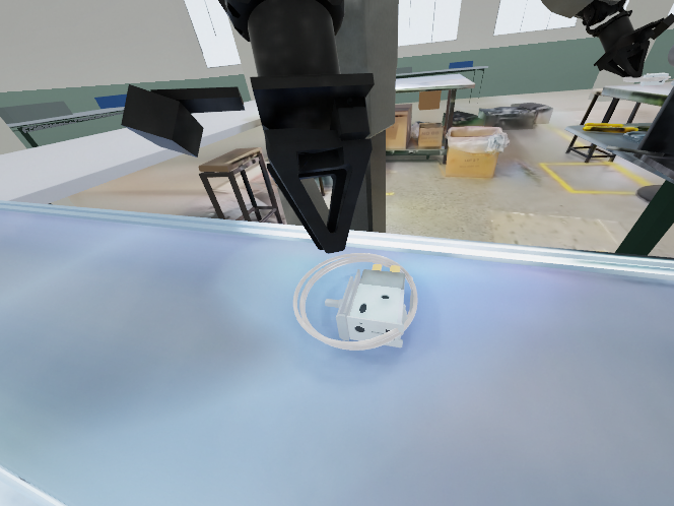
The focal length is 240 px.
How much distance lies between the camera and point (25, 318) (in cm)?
20.8

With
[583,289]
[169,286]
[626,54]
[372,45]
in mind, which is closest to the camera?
[583,289]

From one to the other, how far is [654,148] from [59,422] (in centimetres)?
79.5

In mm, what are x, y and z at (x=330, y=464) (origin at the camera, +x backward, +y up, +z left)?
(-105, -90, 2)

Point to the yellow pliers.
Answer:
(588,127)

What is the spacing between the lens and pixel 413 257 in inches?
8.07

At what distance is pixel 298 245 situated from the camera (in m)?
0.24

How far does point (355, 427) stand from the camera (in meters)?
0.11

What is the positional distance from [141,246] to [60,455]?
0.654 feet

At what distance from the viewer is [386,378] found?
130 mm

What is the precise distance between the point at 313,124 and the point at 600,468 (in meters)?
0.24

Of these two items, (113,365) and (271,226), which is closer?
(113,365)

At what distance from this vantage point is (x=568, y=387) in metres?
0.11

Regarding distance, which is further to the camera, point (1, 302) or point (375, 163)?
point (375, 163)

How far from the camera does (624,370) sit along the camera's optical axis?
0.374 ft

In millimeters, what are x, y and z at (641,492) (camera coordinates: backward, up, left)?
(-83, -89, -113)

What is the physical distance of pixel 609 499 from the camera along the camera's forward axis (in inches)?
3.28
